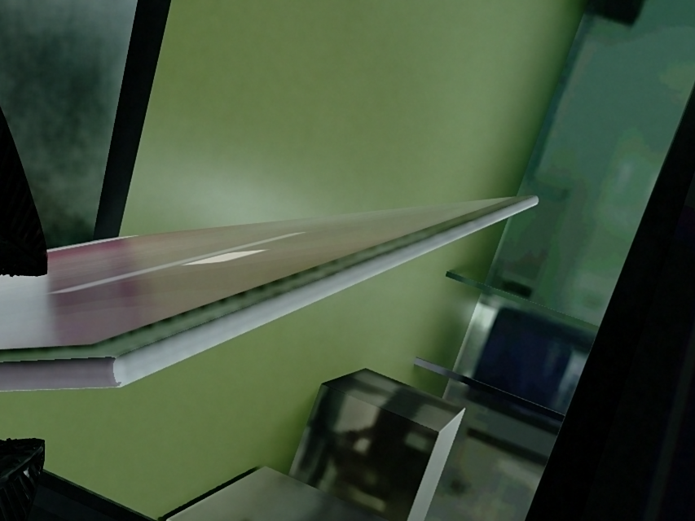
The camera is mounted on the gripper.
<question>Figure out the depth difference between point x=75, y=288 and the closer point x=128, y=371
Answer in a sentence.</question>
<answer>I'd say 104 mm.</answer>
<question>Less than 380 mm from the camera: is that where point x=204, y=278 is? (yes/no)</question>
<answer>yes</answer>
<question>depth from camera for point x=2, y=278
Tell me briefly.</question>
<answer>301 mm, roughly.</answer>
